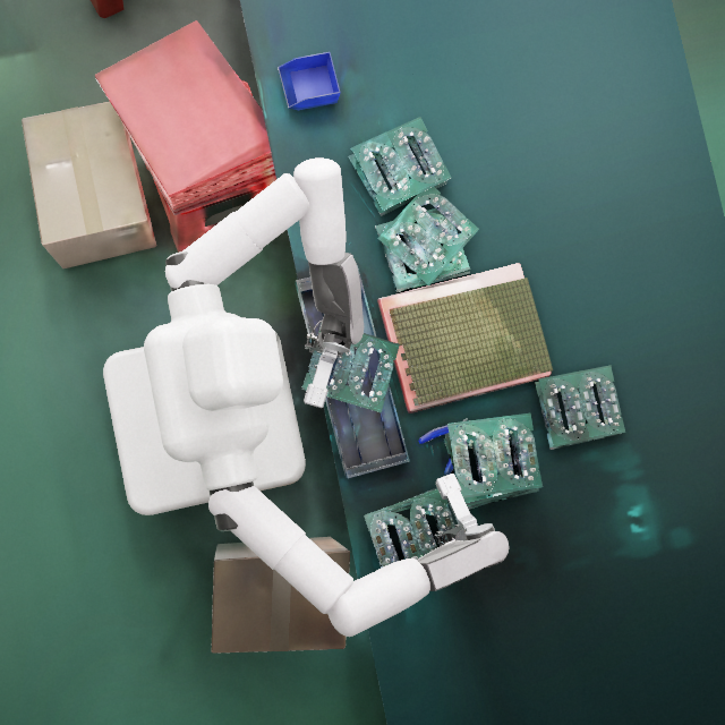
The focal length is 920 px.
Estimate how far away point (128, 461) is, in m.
2.62
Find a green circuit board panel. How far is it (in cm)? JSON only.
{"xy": [361, 354], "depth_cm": 218.3}
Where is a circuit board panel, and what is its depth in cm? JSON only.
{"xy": [429, 150], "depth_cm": 228.3}
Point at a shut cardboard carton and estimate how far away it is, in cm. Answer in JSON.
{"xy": [92, 152], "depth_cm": 264.0}
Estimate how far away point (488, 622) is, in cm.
223.1
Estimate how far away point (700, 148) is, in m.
2.45
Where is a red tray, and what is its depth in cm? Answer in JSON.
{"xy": [180, 121], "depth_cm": 250.3}
